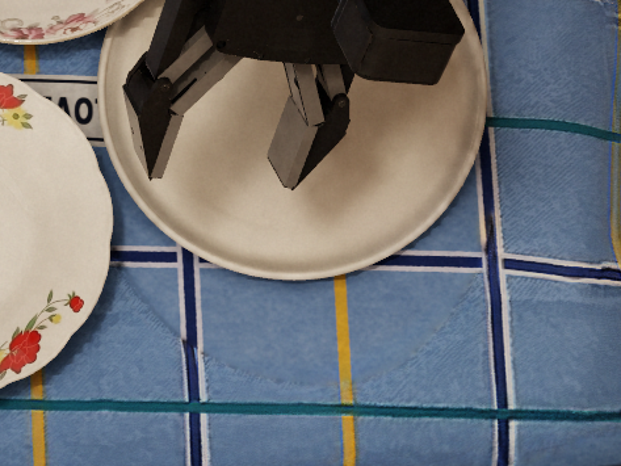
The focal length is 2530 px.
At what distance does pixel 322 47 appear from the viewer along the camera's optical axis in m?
1.18

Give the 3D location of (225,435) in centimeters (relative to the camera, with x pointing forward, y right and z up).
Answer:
(132.8, -4.5, -10.6)

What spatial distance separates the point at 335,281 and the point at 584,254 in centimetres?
13.5

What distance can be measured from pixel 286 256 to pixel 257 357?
56mm

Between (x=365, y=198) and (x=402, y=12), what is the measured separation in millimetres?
294

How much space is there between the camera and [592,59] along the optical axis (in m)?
1.38

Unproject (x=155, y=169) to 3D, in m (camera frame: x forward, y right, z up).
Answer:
(1.209, -0.074, 0.030)

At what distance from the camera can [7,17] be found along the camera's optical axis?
4.426 feet

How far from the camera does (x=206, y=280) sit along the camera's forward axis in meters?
1.34

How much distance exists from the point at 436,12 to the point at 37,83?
349 millimetres

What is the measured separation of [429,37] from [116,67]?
0.33 meters

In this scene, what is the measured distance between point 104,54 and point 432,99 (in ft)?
0.59

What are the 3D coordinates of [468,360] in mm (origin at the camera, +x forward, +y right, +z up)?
(1340, 83, -67)

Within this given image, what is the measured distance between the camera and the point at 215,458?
4.354ft

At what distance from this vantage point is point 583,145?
53.89 inches

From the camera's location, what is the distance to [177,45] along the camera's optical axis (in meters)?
1.17

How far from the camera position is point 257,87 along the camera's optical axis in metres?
1.36

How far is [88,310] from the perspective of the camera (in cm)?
130.7
